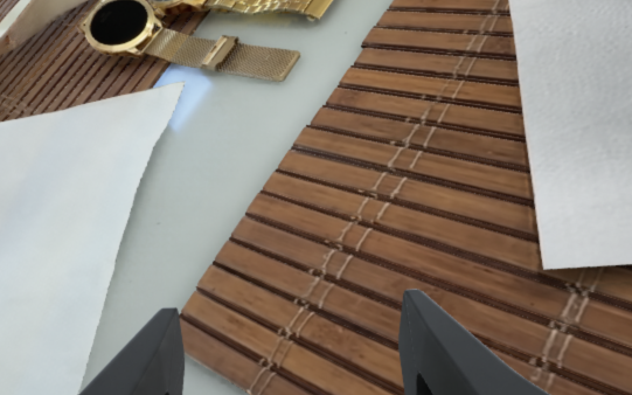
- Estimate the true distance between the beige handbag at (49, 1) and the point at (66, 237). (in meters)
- 0.233 m
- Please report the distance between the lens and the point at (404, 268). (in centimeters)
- 20.9 cm
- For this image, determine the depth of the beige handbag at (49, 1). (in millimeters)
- 446 mm
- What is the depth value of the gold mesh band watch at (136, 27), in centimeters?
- 36.6 cm
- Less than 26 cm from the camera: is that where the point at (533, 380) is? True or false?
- true
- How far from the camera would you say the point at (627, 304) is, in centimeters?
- 17.1 cm
